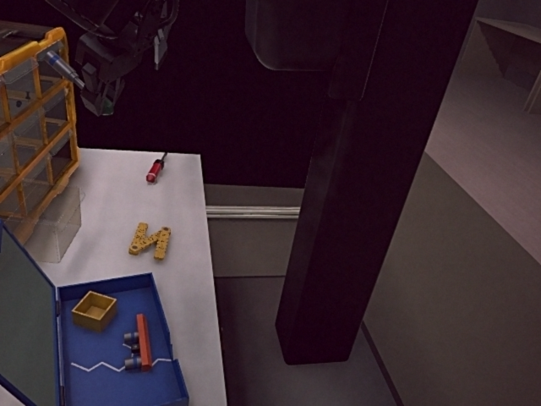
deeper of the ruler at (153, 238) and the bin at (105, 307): The ruler
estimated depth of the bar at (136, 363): 24.3 inches
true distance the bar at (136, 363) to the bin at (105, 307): 4.9 inches
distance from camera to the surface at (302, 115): 85.8 inches
